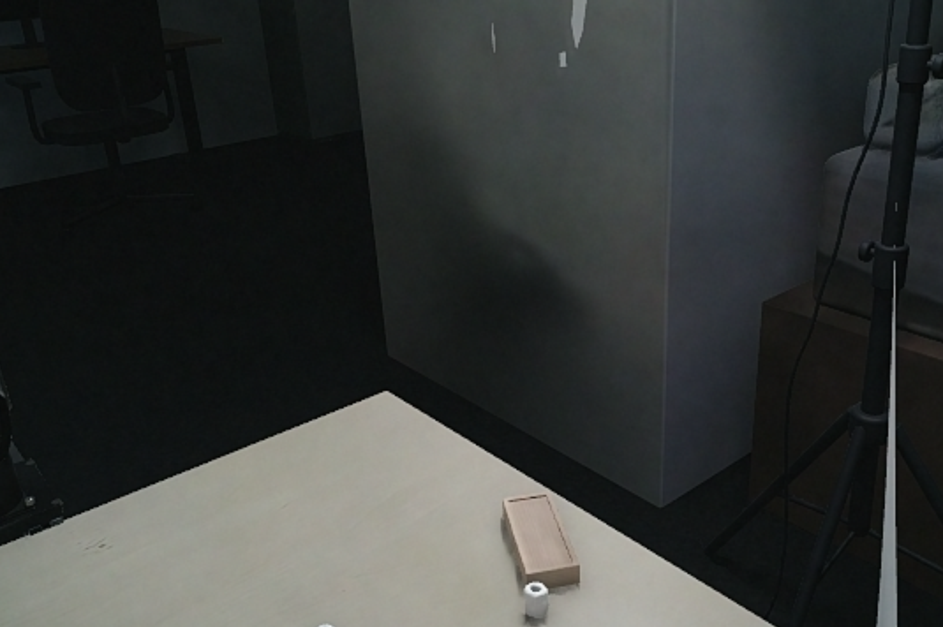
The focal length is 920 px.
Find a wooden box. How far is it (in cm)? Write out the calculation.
Position in the image: (543, 548)
Edges: (513, 549), (567, 532)
Apparent size = √((567 - 513)² + (549 - 532)²) = 57 px
Real size ≈ 4.9 cm
Depth = focal length · real size / apparent size = 920 · 4.9 / 57 = 79.1 cm
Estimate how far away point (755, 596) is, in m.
1.839
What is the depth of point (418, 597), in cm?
77.0
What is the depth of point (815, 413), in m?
1.903
